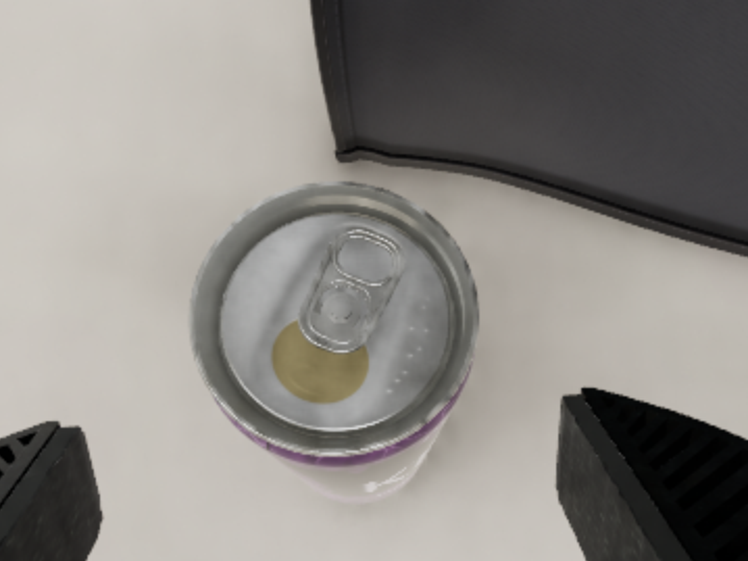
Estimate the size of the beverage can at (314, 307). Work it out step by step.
Physical size ≈ 5.6 cm
Opposite edges: (220, 234), (449, 413)
Size in the image = sqrt((449 - 220)^2 + (413 - 234)^2) = 291 px
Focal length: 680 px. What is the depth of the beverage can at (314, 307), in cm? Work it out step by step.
Distance = focal length * physical size / size in the image = 680 * 5.6 / 291 = 13.1 cm
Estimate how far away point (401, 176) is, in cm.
30.7
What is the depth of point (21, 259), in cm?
28.7
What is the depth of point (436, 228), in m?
0.133
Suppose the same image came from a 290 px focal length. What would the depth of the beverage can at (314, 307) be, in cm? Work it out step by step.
Distance = focal length * physical size / size in the image = 290 * 5.6 / 291 = 5.6 cm
